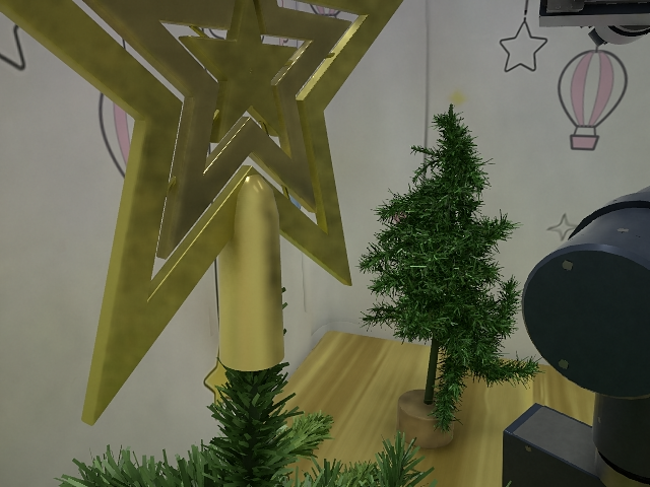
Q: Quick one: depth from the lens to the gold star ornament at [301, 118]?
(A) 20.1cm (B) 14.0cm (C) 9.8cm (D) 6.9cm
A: B
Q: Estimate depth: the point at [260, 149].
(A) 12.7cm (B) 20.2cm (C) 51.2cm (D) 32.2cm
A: A
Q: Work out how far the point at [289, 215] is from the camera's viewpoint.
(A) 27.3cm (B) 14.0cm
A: B
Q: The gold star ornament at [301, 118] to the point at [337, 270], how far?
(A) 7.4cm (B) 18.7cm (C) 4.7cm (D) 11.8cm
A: C
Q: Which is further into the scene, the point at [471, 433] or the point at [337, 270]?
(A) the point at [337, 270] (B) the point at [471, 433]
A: B
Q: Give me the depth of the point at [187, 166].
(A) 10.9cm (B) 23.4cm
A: A
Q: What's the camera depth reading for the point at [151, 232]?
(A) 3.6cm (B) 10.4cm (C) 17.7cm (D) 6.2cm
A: B
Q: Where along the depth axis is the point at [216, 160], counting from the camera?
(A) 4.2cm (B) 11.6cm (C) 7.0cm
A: B
